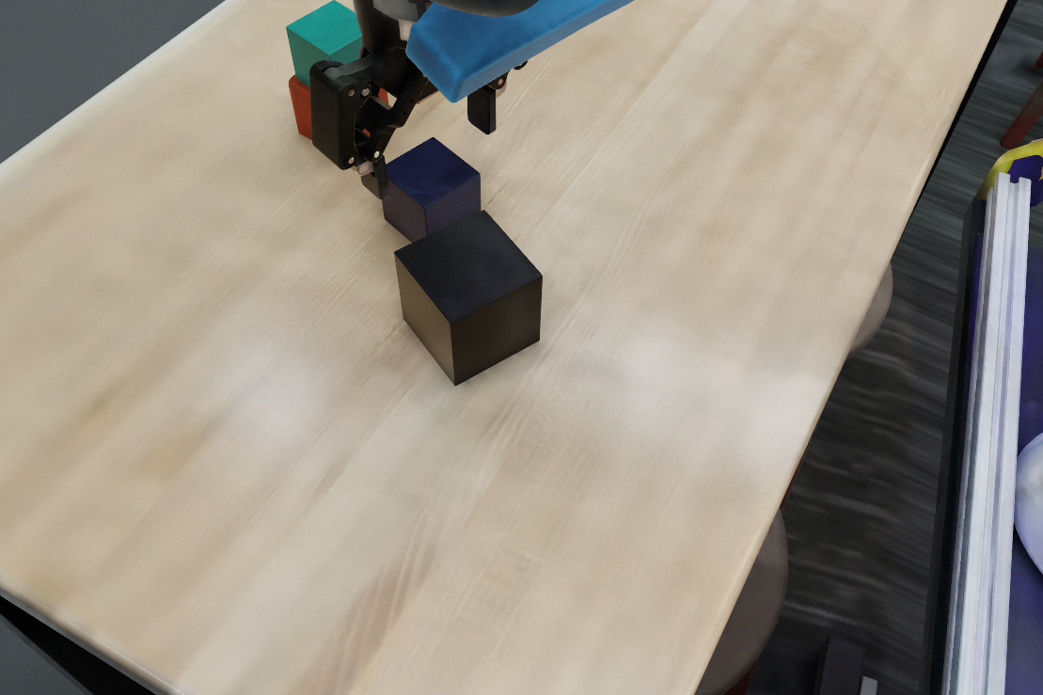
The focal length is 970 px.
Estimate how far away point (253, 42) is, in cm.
79.7
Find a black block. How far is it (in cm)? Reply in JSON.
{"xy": [453, 313], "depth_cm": 56.3}
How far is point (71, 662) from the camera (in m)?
0.936
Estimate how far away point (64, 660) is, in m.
0.925
